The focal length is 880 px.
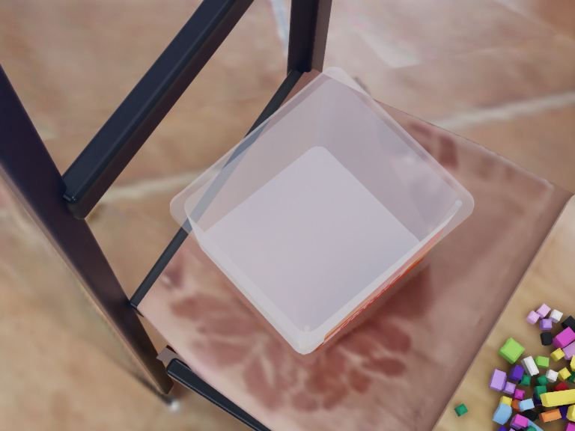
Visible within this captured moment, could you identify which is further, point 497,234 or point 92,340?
point 92,340

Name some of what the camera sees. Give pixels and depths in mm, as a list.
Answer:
- lime green brick (513, 352): 785 mm
- translucent plastic storage box (344, 236): 849 mm
- yellow brick (548, 397): 759 mm
- lilac brick (496, 378): 781 mm
- magenta brick (565, 335): 787 mm
- light blue brick (504, 415): 765 mm

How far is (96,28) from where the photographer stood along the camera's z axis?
1.458 meters

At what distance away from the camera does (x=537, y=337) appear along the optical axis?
802 mm

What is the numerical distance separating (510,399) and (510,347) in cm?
4.6

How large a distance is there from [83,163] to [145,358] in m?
0.485

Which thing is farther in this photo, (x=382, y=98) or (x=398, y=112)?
(x=382, y=98)

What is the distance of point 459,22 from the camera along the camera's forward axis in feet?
4.824

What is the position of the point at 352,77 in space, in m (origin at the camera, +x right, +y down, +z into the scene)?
(0.106, -0.226, 1.434)

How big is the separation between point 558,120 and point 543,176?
103mm

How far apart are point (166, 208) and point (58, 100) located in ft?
0.851

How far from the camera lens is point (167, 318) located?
821mm

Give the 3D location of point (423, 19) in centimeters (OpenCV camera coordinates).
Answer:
(22.8, -33.0, 147.2)

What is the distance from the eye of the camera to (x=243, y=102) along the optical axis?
4.646ft

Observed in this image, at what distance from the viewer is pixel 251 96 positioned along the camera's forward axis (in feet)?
4.658

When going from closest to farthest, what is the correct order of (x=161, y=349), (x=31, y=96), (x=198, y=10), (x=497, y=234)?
(x=198, y=10) → (x=497, y=234) → (x=161, y=349) → (x=31, y=96)

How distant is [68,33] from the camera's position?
4.770ft

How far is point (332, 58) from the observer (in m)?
1.445
